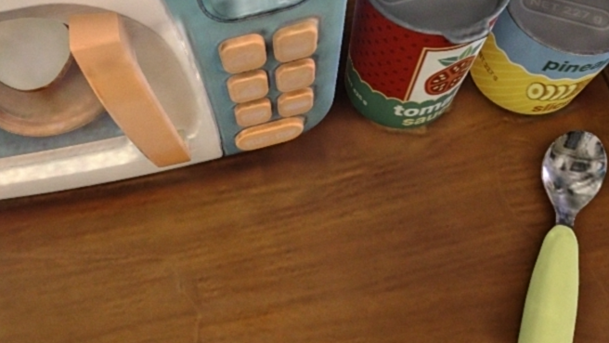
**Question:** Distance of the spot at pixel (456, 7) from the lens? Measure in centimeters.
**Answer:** Estimated at 21.4 cm.

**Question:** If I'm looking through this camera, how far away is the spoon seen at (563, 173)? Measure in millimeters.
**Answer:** It's about 264 mm away.

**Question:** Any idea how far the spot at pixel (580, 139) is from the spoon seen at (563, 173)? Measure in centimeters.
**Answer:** Best guess: 2.0 cm.

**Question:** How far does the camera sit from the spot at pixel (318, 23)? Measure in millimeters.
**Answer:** It's 186 mm away.

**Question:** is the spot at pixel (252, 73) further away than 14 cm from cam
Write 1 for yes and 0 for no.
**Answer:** 1

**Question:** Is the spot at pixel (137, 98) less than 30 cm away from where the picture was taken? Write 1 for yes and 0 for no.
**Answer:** 1

